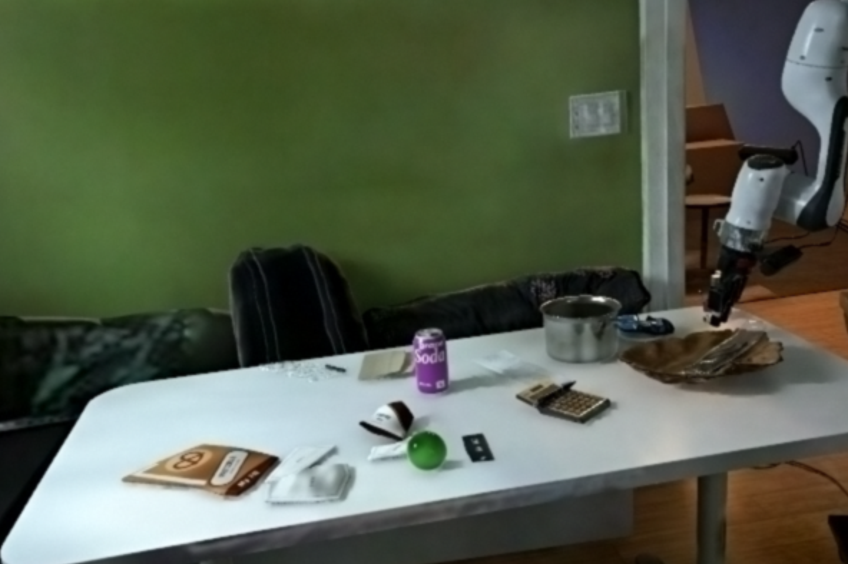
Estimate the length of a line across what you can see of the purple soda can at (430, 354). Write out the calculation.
Real size ≈ 13.2 cm
Edges: (428, 329), (434, 394)
Size in the image = √((434 - 428)² + (394 - 329)²) = 65 px
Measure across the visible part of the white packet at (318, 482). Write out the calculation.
Real size ≈ 13.1 cm
Edges: (266, 488), (349, 480)
Size in the image = √((349 - 266)² + (488 - 480)²) = 83 px
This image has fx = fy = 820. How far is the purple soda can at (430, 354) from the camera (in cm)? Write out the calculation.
Distance from the camera = focal length · real size / size in the image = 820 · 13.2 / 65 = 166.5 cm
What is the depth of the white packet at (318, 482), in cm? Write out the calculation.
Distance from the camera = focal length · real size / size in the image = 820 · 13.1 / 83 = 129.4 cm
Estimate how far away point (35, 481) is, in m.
1.980
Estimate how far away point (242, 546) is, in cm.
120.4
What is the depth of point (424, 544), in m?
2.368
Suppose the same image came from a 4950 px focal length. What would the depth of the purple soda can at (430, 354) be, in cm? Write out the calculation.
Distance from the camera = focal length · real size / size in the image = 4950 · 13.2 / 65 = 1005.2 cm
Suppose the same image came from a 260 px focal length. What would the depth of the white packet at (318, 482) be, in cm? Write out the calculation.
Distance from the camera = focal length · real size / size in the image = 260 · 13.1 / 83 = 41.0 cm
